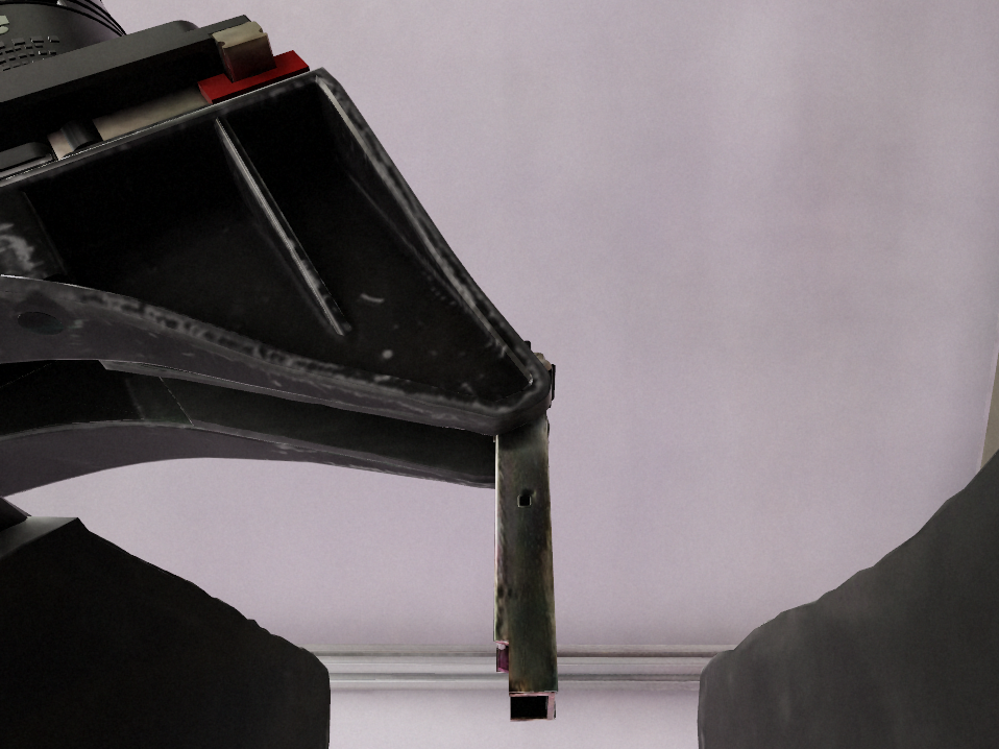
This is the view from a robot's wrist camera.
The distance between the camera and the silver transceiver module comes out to 115 mm.
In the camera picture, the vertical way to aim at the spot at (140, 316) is up.
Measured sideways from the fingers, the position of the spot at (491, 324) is 4 mm to the left.
